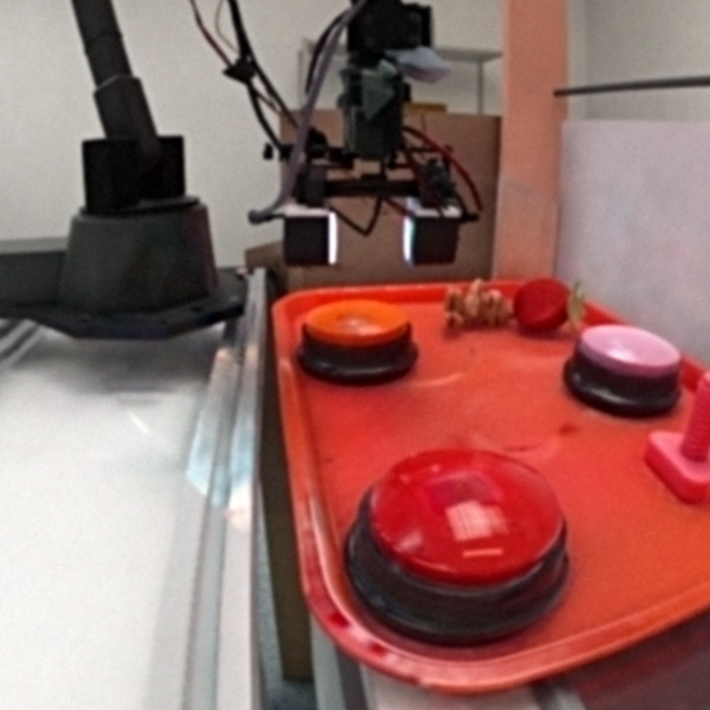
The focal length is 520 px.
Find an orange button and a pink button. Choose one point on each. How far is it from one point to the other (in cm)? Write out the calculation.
Orange button: at (346, 335), depth ≈ 33.0 cm
Pink button: at (600, 373), depth ≈ 28.6 cm
Offset in the image plane ≈ 15.7 cm
Depth offset = 33.0 − 28.6 = 4.4 cm
Distance = √(offset in the image plane² + depth offset²) = √(15.7² + 4.4²) = 16.3 cm
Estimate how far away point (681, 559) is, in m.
0.163
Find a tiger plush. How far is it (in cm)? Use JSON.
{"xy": [456, 307], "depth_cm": 41.7}
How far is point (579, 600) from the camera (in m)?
0.155
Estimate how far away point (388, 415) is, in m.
0.298
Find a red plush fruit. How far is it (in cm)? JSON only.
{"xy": [549, 305], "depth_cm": 39.7}
